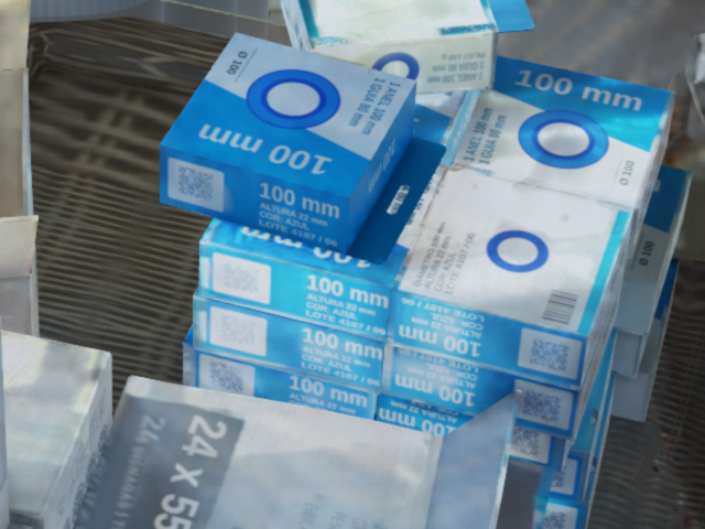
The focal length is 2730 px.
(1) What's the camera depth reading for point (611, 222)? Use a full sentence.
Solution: The estimated depth of point (611, 222) from the camera is 1.7m.
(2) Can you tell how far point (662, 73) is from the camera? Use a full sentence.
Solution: The image puts point (662, 73) at a depth of 2.7m.
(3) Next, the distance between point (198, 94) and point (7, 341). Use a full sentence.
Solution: The segment joining point (198, 94) and point (7, 341) has a length of 0.2m.
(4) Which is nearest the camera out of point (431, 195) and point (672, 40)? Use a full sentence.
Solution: In the depth comparison of point (431, 195) and point (672, 40), the closer one is point (431, 195).
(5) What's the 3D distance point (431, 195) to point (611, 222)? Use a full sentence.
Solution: The 3D distance between point (431, 195) and point (611, 222) comes to 0.1m.
